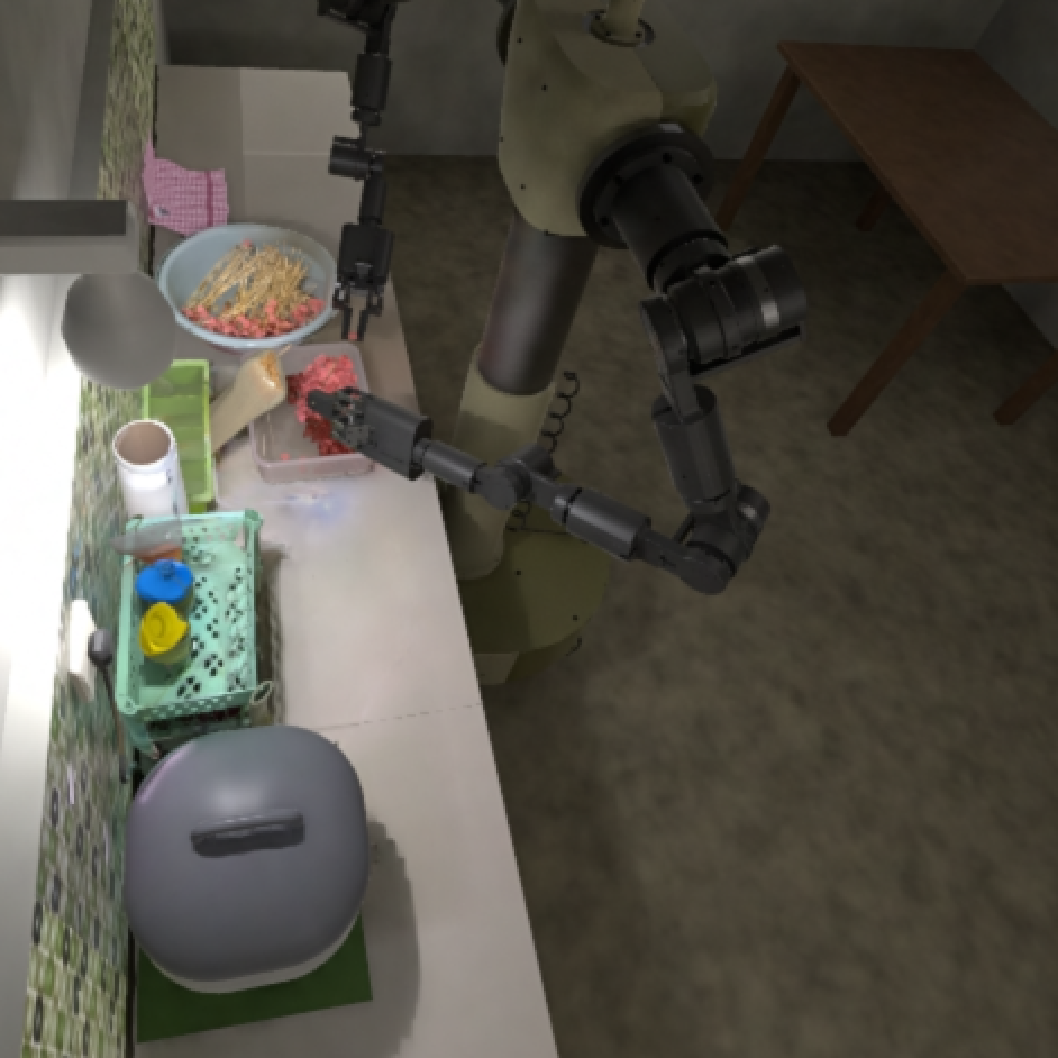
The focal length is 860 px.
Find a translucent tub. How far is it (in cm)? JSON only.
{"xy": [288, 423], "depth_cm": 160.9}
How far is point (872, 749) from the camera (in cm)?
219.8
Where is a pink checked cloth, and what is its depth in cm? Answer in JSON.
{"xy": [196, 194], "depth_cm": 196.9}
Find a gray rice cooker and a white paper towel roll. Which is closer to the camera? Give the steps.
Gray rice cooker: at (293, 845), depth ≈ 96.5 cm
White paper towel roll: at (138, 445), depth ≈ 122.0 cm
Compare the depths: 96.5 < 122.0
Answer: gray rice cooker
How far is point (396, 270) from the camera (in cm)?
306.7
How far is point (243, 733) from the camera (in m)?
1.066
